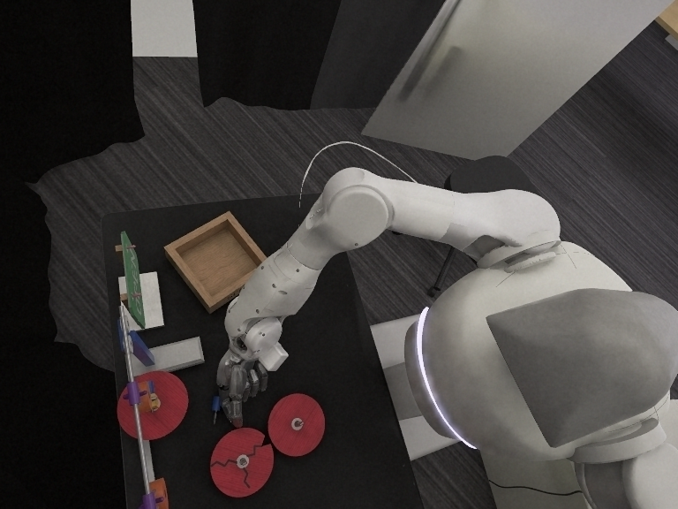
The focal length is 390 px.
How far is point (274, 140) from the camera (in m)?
2.107
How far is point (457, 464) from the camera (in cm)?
171.2
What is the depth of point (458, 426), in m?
0.684
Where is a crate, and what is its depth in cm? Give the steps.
Position in the image: (230, 259)
Edge pixels: (185, 282), (248, 235)
Size in pixels = √((248 - 185)² + (282 - 235)²) = 79 px
Physical size ≈ 18.3 cm
Depth = focal length × physical size / size in pixels = 390 × 18.3 / 79 = 90.3 cm
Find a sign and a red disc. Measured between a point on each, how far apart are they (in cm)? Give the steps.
Sign: at (133, 276), depth ≈ 76.6 cm
Red disc: at (303, 410), depth ≈ 86.2 cm
Offset across the image ≈ 43.9 cm
Depth offset = 86.2 - 76.6 = 9.6 cm
Straight-line distance = √(offset across the image² + depth offset²) = √(43.9² + 9.6²) = 44.9 cm
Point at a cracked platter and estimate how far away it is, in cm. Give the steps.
Position in the image: (230, 467)
Edge pixels: (211, 462), (273, 462)
Size in pixels = 273 - 211 = 62 px
Physical size ≈ 12.2 cm
Depth = focal length × physical size / size in pixels = 390 × 12.2 / 62 = 76.7 cm
